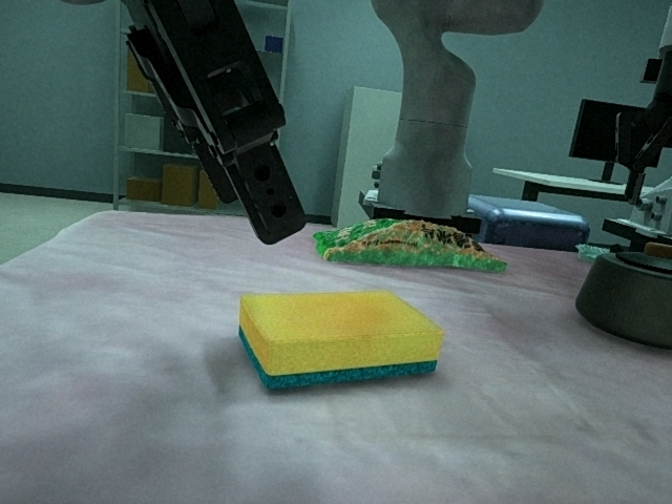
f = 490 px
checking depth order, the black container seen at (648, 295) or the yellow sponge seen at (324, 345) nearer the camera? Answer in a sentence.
I'd say the yellow sponge.

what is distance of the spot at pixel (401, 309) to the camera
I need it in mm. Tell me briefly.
About 305mm.

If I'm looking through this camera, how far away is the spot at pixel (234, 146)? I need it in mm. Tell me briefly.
Around 167mm.

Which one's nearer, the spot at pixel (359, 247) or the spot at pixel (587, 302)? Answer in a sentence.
The spot at pixel (587, 302) sits closer.

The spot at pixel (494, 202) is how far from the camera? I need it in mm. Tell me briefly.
Close to 959mm.

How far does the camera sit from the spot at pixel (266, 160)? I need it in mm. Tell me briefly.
189mm from the camera.

